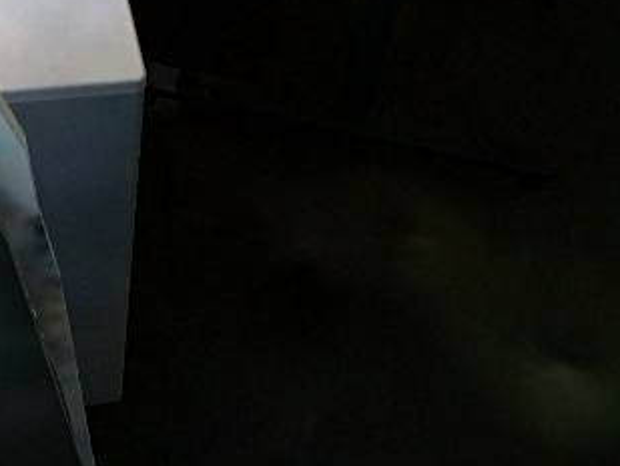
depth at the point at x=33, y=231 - 1.40 m.
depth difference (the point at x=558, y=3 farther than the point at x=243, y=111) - 0.47 m.
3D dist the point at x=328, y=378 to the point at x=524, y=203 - 0.65 m.
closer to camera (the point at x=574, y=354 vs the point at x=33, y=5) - The point at x=33, y=5.
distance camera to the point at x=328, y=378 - 2.67 m.
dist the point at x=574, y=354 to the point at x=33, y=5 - 1.44 m.
